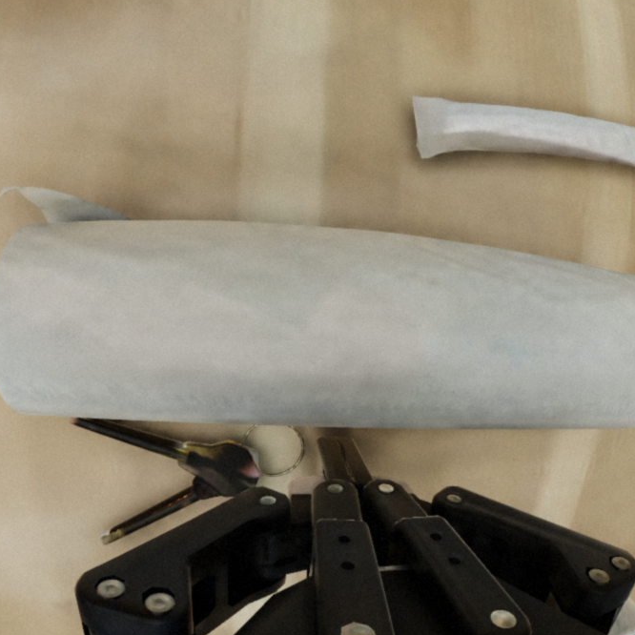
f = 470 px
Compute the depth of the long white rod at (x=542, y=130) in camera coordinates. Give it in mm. Somewhere near 144mm.
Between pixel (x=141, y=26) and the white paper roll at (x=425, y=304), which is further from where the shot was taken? Pixel (x=141, y=26) lies farther out.
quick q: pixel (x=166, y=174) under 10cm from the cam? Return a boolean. False
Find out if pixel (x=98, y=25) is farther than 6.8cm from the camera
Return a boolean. True
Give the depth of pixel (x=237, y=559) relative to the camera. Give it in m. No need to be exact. That's 0.11m.
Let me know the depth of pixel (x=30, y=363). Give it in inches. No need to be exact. It's 4in away.
